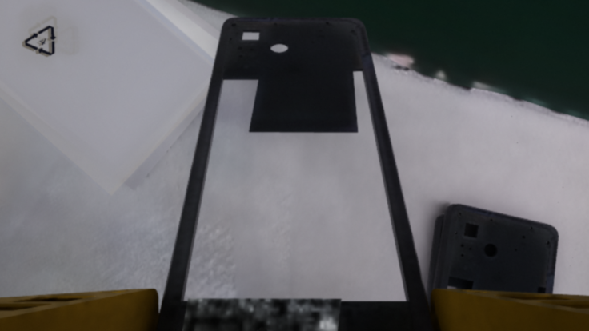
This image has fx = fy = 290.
### how far away is the spot at pixel column 218, row 320 from the camera in this shot
Use millimeters. Just the number.
77

### how far away is the spot at pixel column 372, row 32 from the camera in this shot
Use millimeters. Just the number.
220

### how far away is the spot at pixel column 536, row 101 from the camera in this shot
Use millimeters. Just the number.
222

### how far away is the spot at pixel column 446, row 268 from the camera in this shot
Use millimeters. Just the number.
184

### how far away is the spot at pixel column 488, row 286 from the camera in this shot
Use millimeters. Just the number.
185

